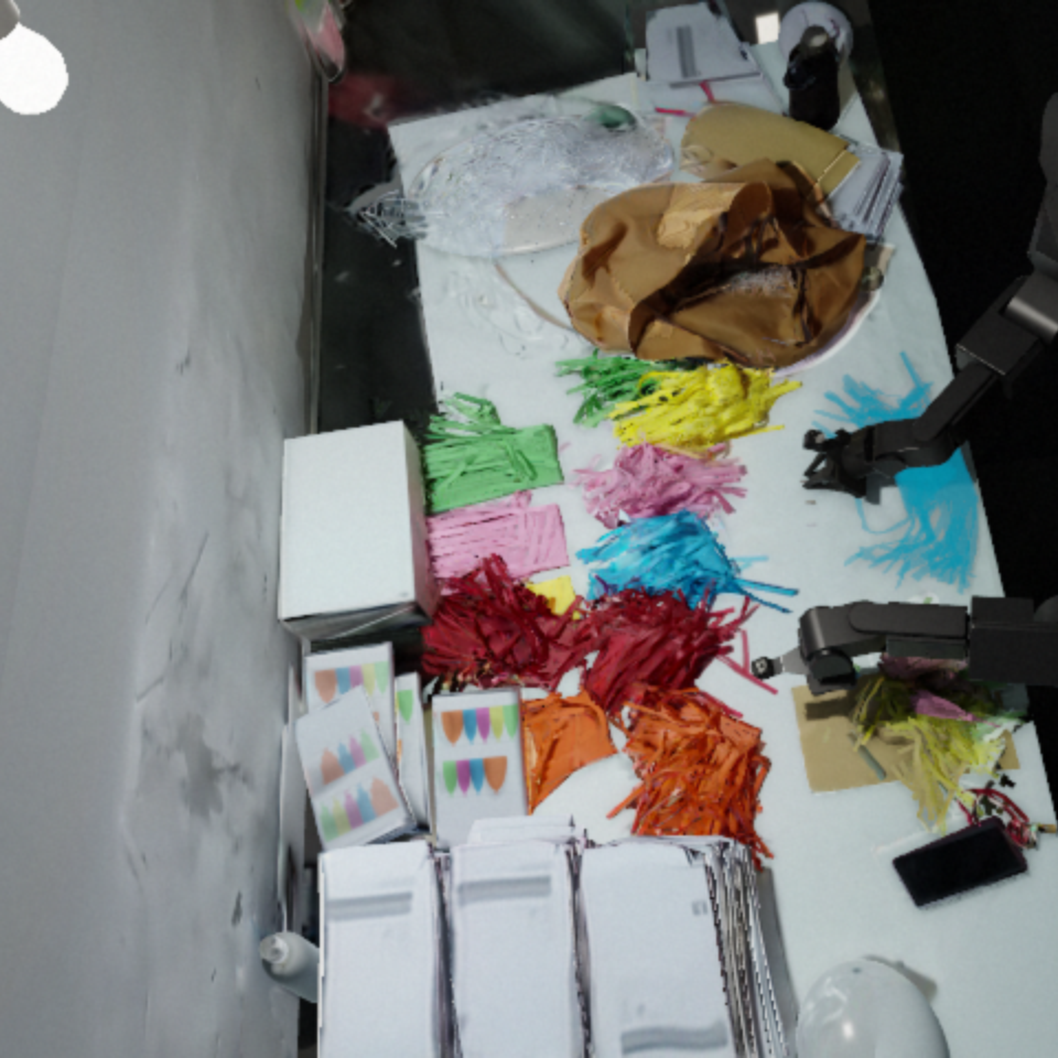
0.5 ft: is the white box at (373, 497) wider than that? Yes.
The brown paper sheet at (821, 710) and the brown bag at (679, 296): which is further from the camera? The brown bag.
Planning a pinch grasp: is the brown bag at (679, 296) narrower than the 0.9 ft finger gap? No.
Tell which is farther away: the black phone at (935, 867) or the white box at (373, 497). The white box.
